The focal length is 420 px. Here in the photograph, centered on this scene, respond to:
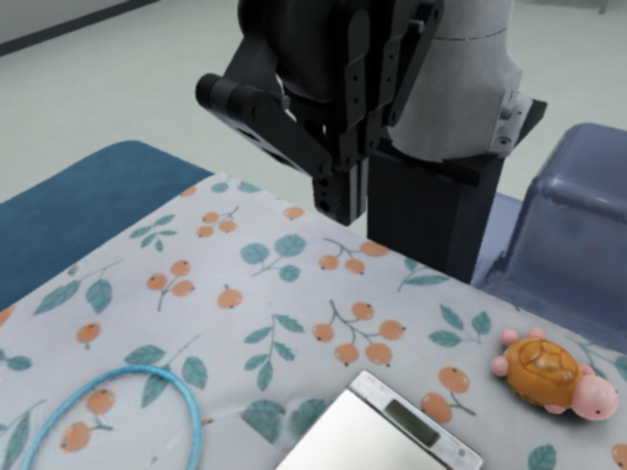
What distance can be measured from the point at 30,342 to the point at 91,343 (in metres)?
0.061

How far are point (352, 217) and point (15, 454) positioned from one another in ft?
1.053

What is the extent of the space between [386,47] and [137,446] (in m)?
0.321

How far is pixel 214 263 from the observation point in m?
0.445

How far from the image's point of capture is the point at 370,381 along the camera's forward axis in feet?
1.078

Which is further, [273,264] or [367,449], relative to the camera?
[273,264]

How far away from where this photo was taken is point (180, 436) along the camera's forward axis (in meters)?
0.318

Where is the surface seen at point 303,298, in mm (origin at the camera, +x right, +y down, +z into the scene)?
(-10, 61, 403)

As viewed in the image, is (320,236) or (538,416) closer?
(538,416)

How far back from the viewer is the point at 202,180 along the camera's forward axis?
557mm

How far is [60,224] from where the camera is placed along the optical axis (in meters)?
0.516

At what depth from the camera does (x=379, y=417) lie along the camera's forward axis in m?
0.299

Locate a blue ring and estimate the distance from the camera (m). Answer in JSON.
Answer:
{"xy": [80, 392], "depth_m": 0.346}

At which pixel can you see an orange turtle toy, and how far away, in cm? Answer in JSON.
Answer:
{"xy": [530, 360], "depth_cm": 31.0}

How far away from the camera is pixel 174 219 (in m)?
0.503

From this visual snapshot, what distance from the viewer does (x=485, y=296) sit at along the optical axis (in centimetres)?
38.6

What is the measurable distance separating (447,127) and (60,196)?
1.659 ft

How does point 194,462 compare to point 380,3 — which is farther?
point 194,462

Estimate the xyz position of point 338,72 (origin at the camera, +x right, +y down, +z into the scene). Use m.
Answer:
(0.009, -0.058, 0.150)
